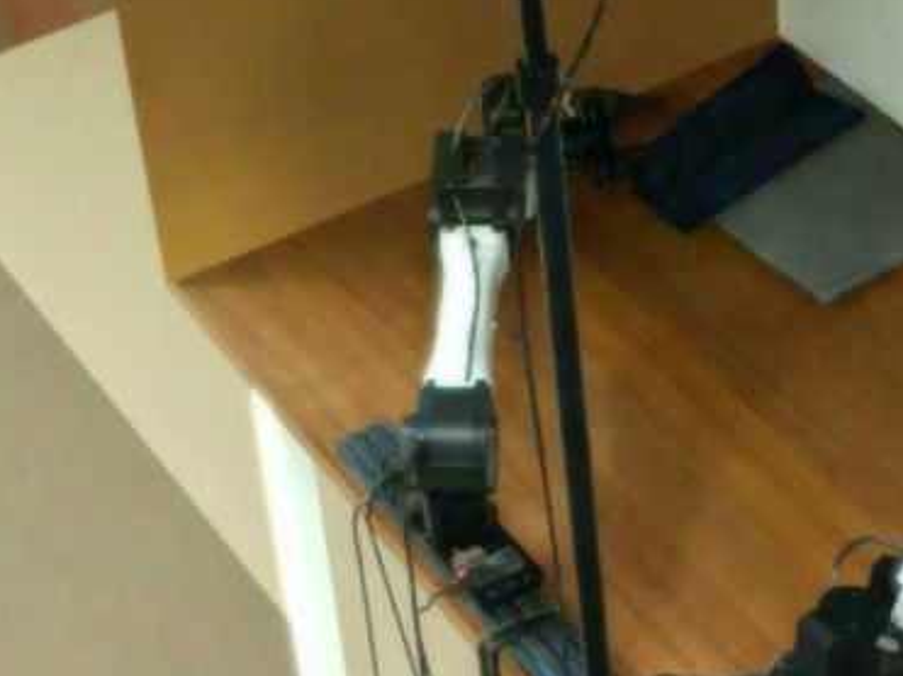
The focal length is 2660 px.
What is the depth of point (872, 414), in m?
2.651
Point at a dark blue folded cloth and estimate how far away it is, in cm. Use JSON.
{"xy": [758, 110], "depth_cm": 302.4}
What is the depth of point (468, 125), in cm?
304.6
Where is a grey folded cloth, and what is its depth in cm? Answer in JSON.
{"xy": [865, 193], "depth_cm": 292.3}
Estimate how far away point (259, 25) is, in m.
2.832
